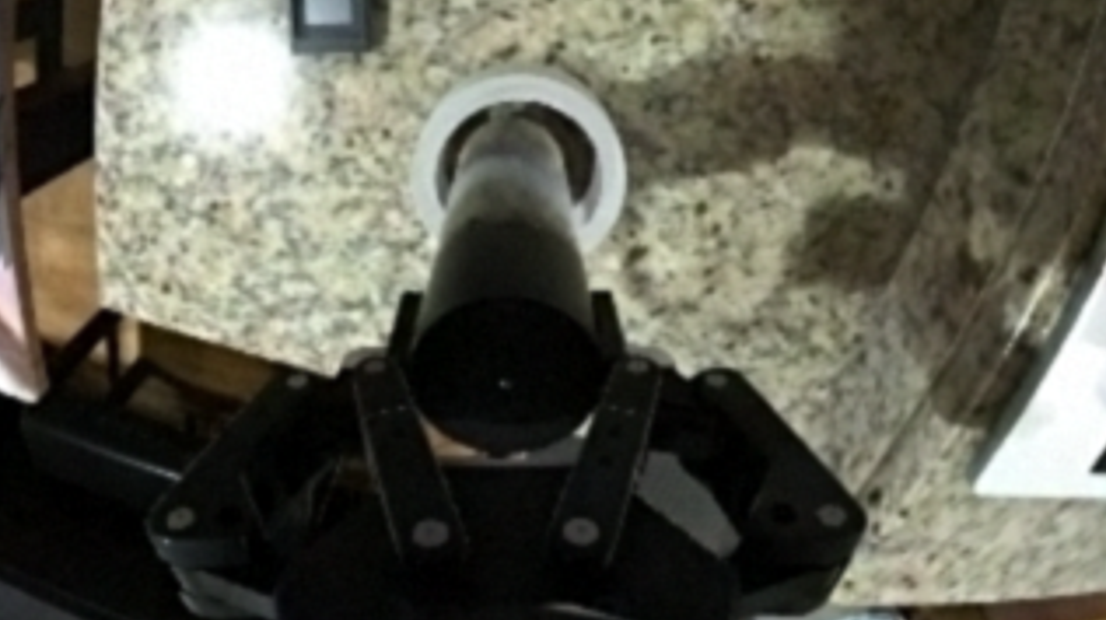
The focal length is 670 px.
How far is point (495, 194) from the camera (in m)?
0.22
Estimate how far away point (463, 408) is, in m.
0.17
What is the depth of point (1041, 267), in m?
0.23
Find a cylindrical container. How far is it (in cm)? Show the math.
Position in the image: (519, 173)
Endpoints: (451, 187), (569, 193)
Span in the image = sqrt((569 - 451)^2 + (193 - 187)^2) = 118 px
True span ≈ 4.4 cm
Depth = focal length * true span / span in the image = 670 * 4.4 / 118 = 25.0 cm
